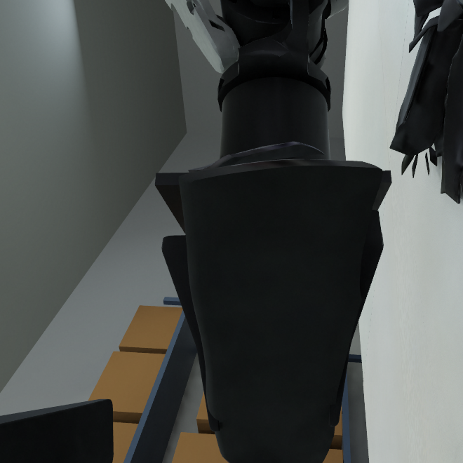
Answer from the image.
How far must the arm move sideways so the gripper is aligned with the spot at pixel x=285, y=313 in meters?
left 0.006 metres
